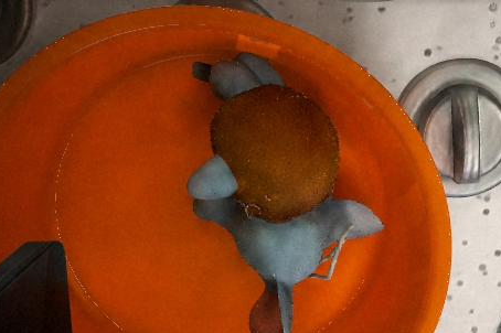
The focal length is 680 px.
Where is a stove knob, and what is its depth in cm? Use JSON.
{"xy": [477, 130], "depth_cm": 24.0}
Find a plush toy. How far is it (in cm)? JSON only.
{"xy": [285, 201], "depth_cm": 20.4}
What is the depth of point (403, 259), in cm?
23.8
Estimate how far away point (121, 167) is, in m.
0.25
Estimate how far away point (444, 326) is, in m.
0.29
